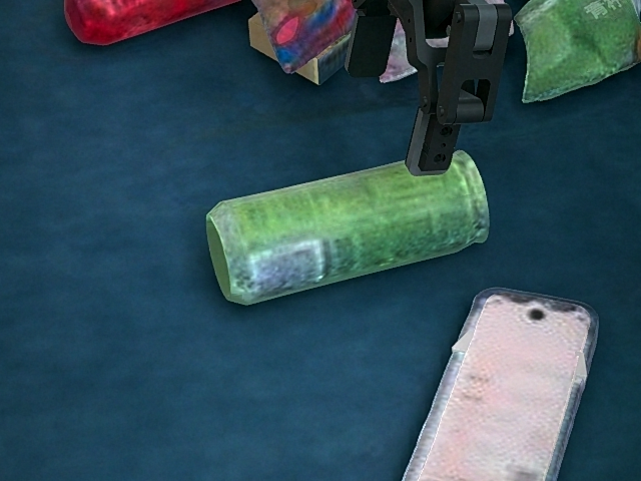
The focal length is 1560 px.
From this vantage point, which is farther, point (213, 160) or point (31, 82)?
point (31, 82)

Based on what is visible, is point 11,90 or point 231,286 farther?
point 11,90

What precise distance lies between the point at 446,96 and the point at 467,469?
175 mm

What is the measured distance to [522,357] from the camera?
78.6cm

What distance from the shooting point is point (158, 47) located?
3.411 feet

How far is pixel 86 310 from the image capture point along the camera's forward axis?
850 mm

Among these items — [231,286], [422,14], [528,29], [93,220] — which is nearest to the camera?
[422,14]

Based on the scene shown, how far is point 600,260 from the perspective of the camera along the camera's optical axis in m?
0.864

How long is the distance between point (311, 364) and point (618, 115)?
0.280m

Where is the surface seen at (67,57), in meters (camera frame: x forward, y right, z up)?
(1.035, -0.168, 0.122)

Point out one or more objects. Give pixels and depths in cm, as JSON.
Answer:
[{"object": "phone case package", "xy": [510, 389], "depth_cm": 77.0}, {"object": "green can", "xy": [400, 229], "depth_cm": 83.0}]

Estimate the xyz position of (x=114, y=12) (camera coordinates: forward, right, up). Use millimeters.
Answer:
(1013, -134, 148)

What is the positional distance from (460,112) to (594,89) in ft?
0.920

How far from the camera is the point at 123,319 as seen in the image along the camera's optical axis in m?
0.843

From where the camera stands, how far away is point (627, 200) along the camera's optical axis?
0.901 metres

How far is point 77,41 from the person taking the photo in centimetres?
104.9

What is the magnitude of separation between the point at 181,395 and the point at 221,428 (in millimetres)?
32

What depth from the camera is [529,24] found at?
977 mm
